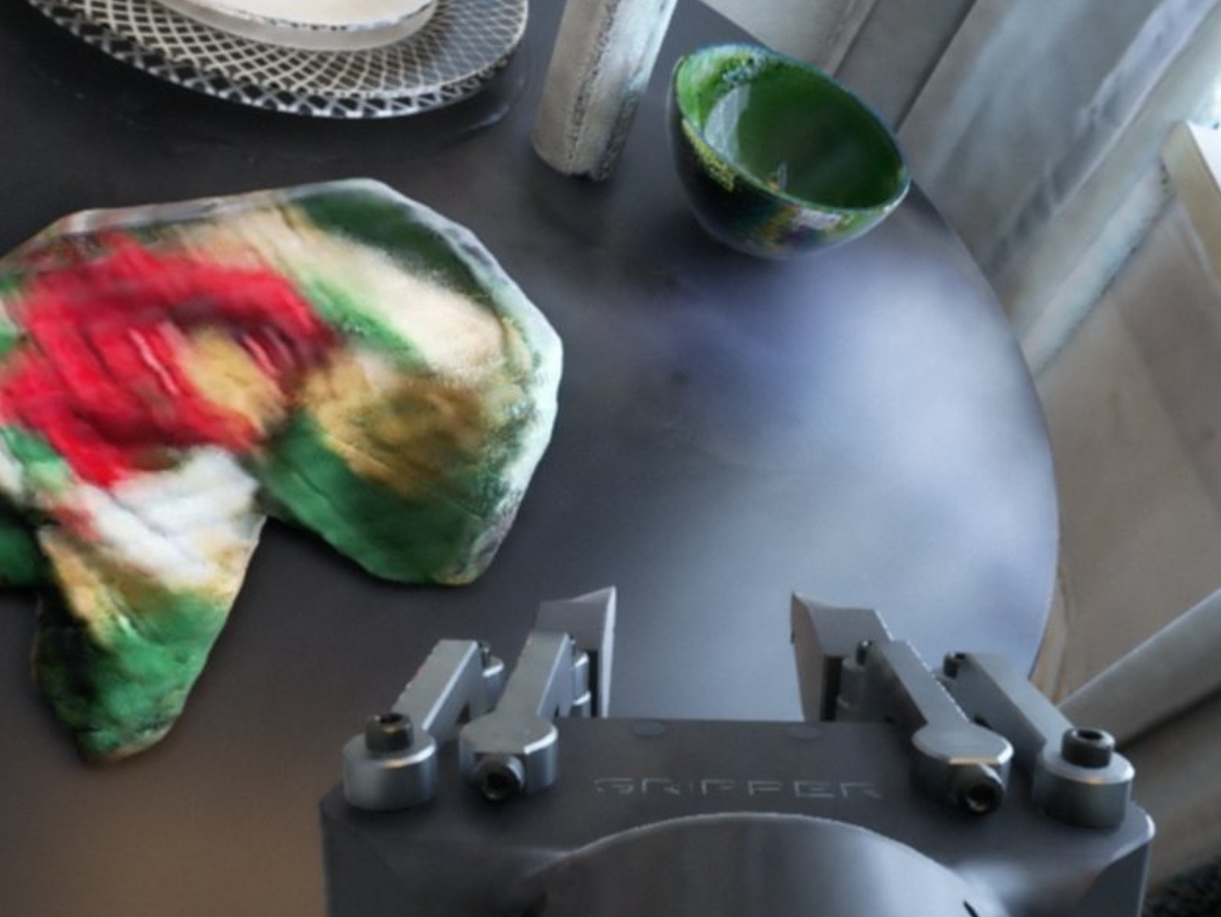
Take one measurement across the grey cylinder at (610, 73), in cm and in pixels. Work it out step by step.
Real size ≈ 4.9 cm
Edge pixels: (553, 53), (646, 86)
Apparent size = √((646 − 553)² + (86 − 53)²) = 99 px
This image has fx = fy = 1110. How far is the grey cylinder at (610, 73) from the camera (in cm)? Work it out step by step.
Depth = focal length × real size ÷ apparent size = 1110 × 4.9 ÷ 99 = 54.9 cm
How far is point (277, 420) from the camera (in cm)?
43.2
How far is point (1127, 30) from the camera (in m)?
0.62
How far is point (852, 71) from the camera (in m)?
0.85
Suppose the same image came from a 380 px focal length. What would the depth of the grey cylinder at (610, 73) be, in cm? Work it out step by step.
Depth = focal length × real size ÷ apparent size = 380 × 4.9 ÷ 99 = 18.8 cm
